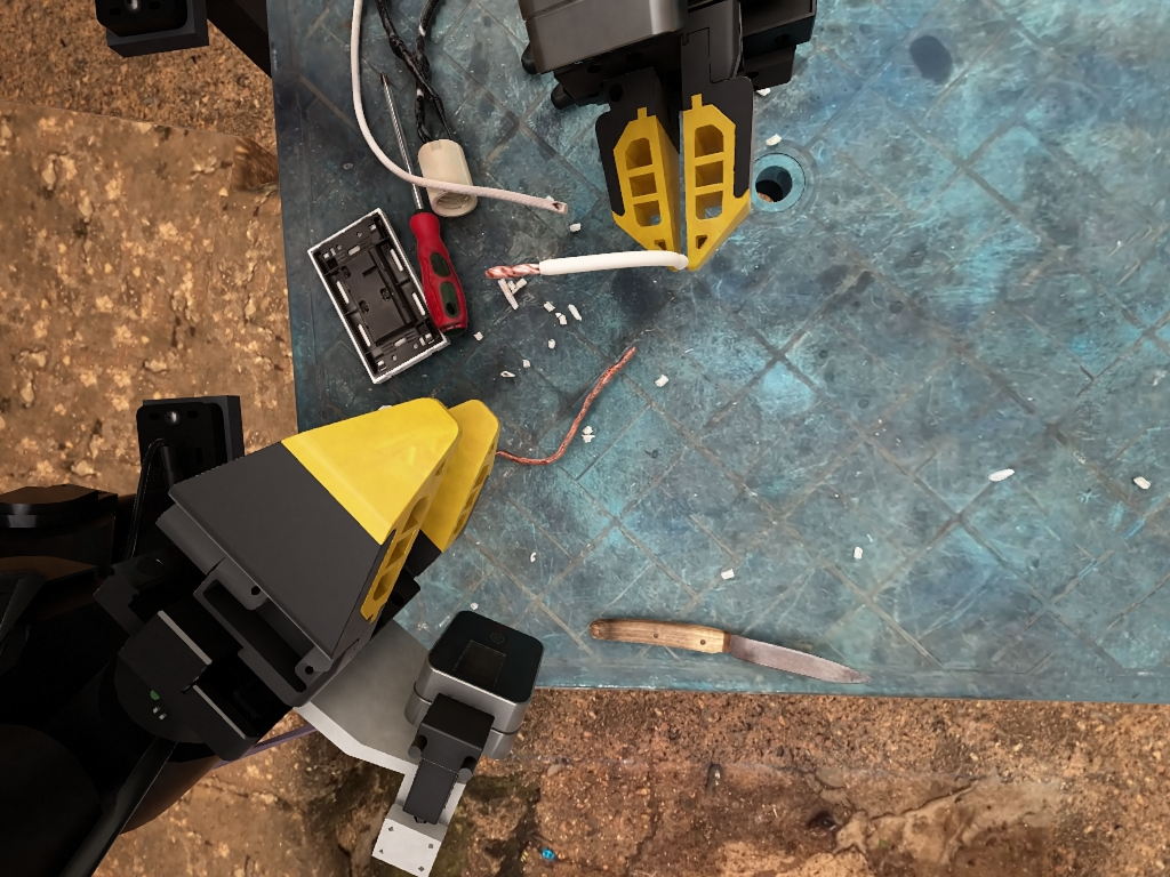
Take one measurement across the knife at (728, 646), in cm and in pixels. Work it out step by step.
Physical span ~ 19.7 cm
Opposite edges: (591, 621), (860, 671)
Apparent span = sqrt((860 - 591)**2 + (671 - 621)**2) = 274 px
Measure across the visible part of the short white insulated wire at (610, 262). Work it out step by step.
Physical span ~ 8.1 cm
Opposite edges: (492, 268), (687, 259)
Apparent span = sqrt((687 - 492)**2 + (268 - 259)**2) = 195 px
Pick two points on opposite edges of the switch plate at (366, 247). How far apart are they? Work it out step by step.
Physical span ~ 12.4 cm
Opposite edges: (344, 228), (413, 365)
Apparent span = sqrt((413 - 344)**2 + (365 - 228)**2) = 153 px
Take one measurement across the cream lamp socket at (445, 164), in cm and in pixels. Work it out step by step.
Physical span ~ 3.4 cm
Opposite edges: (421, 172), (465, 159)
Apparent span = sqrt((465 - 421)**2 + (172 - 159)**2) = 46 px
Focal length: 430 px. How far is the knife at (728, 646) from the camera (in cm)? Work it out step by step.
Depth = focal length * physical span / apparent span = 430 * 19.7 / 274 = 30.9 cm
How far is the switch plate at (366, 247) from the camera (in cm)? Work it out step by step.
Depth = focal length * physical span / apparent span = 430 * 12.4 / 153 = 34.8 cm
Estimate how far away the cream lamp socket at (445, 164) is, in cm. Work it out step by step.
Depth = focal length * physical span / apparent span = 430 * 3.4 / 46 = 31.8 cm
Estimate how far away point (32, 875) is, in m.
0.114
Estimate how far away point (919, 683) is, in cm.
33.0
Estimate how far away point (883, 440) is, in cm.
32.3
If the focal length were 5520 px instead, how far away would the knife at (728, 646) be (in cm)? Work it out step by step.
Depth = focal length * physical span / apparent span = 5520 * 19.7 / 274 = 396.9 cm
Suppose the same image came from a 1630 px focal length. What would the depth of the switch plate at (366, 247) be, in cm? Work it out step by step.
Depth = focal length * physical span / apparent span = 1630 * 12.4 / 153 = 132.1 cm
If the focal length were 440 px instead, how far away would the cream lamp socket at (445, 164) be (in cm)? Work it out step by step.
Depth = focal length * physical span / apparent span = 440 * 3.4 / 46 = 32.5 cm
